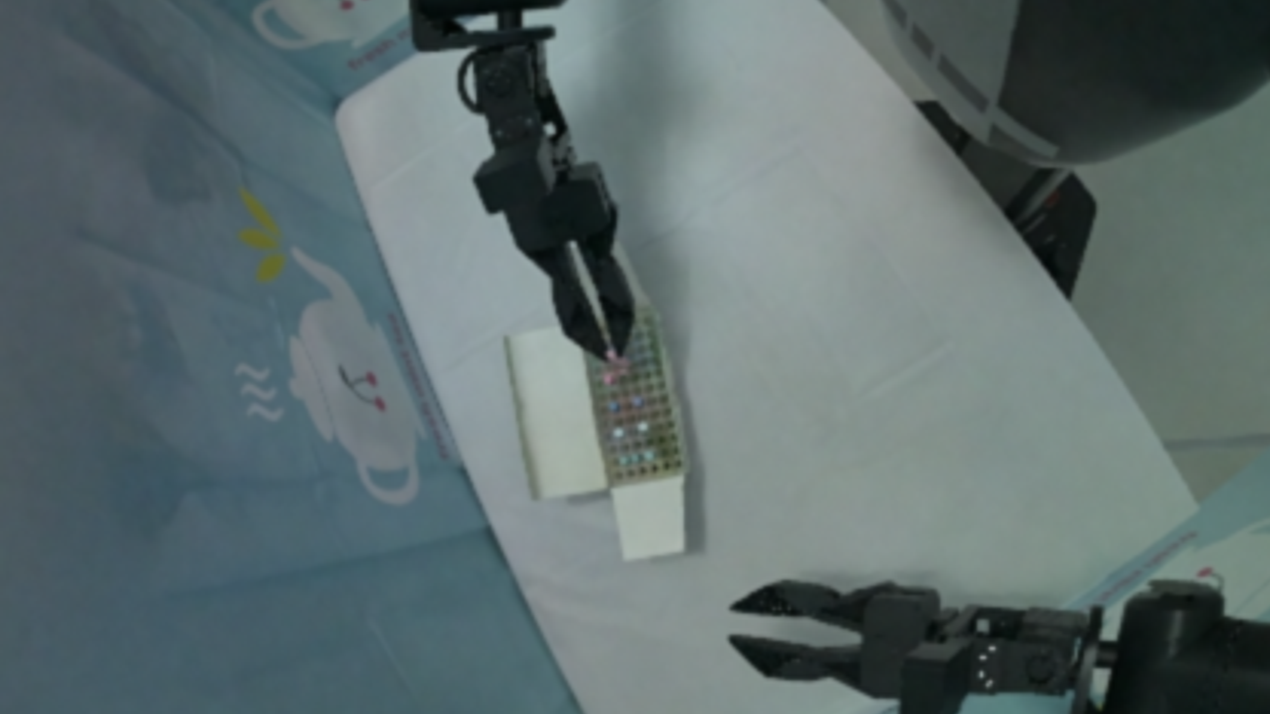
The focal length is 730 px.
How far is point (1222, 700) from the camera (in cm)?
33.0
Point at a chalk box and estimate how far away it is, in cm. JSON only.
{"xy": [651, 529], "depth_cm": 68.5}
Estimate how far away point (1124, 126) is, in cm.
34.8
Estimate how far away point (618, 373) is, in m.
0.74
